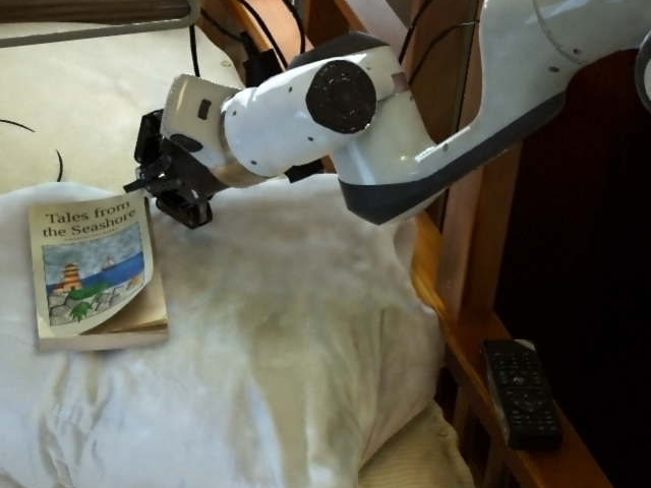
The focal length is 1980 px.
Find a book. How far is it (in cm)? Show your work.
Position in the image: (103, 255)
Opposite edges: (33, 281), (158, 264)
Span in pixels = √((158 − 33)² + (281 − 264)²) = 126 px
Real span ≈ 12.4 cm
Depth = focal length × real span ÷ span in pixels = 1980 × 12.4 ÷ 126 = 194.9 cm
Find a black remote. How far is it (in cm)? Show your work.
Position in the image: (536, 409)
Opposite edges: (493, 403), (548, 386)
Span in pixels = √((548 − 493)² + (403 − 386)²) = 58 px
Real span ≈ 5.9 cm
Depth = focal length × real span ÷ span in pixels = 1980 × 5.9 ÷ 58 = 201.4 cm
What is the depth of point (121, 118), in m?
2.591
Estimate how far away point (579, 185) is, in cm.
290.4
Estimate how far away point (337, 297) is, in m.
1.984
